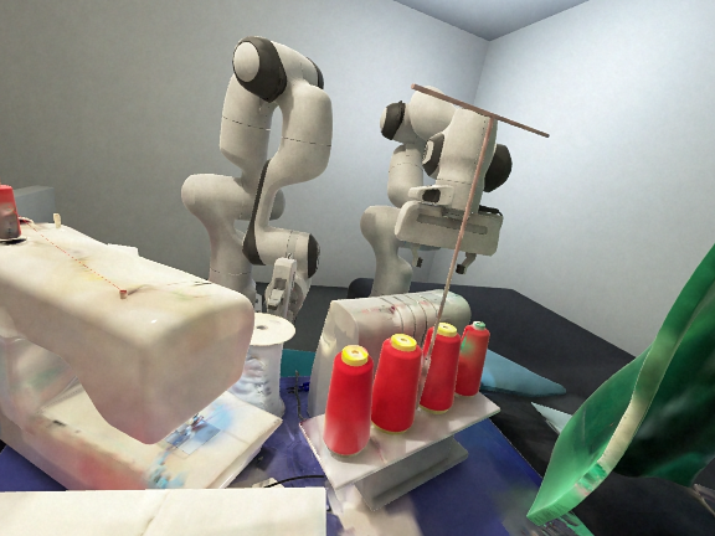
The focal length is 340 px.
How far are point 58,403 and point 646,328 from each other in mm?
2260

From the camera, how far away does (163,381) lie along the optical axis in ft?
1.112

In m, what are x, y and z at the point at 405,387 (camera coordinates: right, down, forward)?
(0.063, 0.152, 0.425)

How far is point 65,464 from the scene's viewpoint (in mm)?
453

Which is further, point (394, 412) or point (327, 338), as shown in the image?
point (327, 338)

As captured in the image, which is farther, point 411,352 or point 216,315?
point 411,352

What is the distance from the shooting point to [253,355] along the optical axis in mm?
582

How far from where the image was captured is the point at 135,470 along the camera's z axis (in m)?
0.408

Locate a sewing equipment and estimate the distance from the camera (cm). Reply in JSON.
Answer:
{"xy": [427, 434], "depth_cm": 45.5}

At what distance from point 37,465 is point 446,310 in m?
0.641

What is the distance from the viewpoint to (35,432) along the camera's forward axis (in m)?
0.460

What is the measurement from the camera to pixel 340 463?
15.59 inches

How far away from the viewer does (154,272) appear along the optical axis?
1.428 ft

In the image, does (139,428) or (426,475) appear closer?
(139,428)

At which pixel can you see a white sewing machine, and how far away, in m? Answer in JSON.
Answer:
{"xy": [56, 359], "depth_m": 0.471}

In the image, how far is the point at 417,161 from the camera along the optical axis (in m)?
1.011

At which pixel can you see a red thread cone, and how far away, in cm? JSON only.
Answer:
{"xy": [354, 428], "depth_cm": 38.9}

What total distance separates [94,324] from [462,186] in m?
0.534

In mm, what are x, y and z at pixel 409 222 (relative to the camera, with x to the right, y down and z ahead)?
(97, -83, 606)

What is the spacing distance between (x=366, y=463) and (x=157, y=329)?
275 mm
